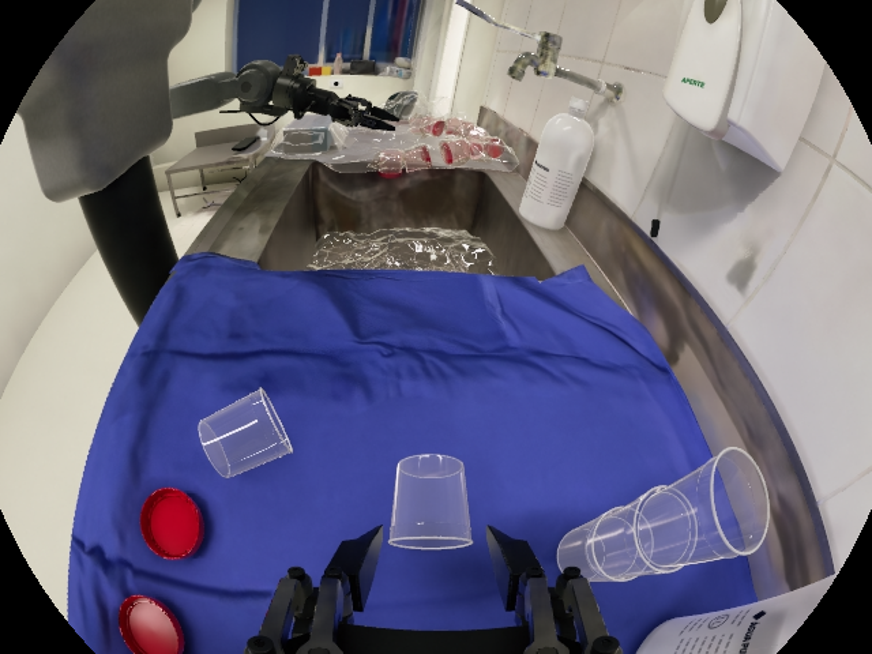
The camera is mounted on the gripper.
To line up on the point at (472, 616), the camera view shows the gripper should go down.
To line up on the point at (735, 322), the camera view shows the gripper should go up.
To center on the point at (338, 484), the arm must translate left.
Measured sideways from the fingers, the position of the point at (735, 322) is 11.8 inches right.
The lateral move that lines the hand up with the point at (472, 616) is 0.9 inches right.
The forward offset of the point at (472, 616) from the gripper's fingertips along the gripper's pointing direction is 0.4 inches.
Along the gripper's pointing direction, the point at (735, 322) lies ahead of the fingertips by 2.4 inches.
